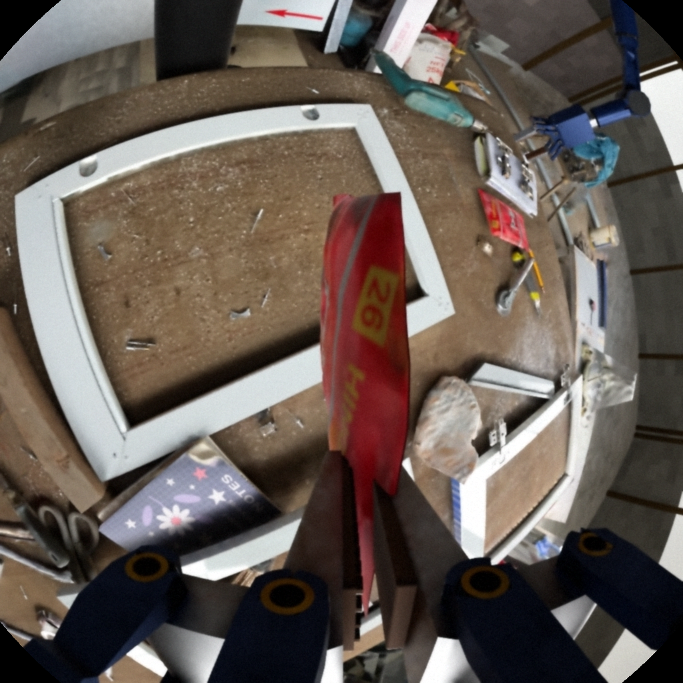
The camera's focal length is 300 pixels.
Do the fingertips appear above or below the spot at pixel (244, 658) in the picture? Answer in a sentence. In the picture, the fingertips are above the spot at pixel (244, 658).
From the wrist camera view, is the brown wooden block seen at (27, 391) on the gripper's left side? Yes
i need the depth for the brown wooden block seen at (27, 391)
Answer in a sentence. The brown wooden block seen at (27, 391) sits 0.215 metres from the camera.
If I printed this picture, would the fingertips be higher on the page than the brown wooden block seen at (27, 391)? No.
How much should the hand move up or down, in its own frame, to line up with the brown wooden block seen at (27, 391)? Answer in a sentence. The up/down offset of the brown wooden block seen at (27, 391) from the tool axis, in the gripper's own frame, is 0.017 metres down.
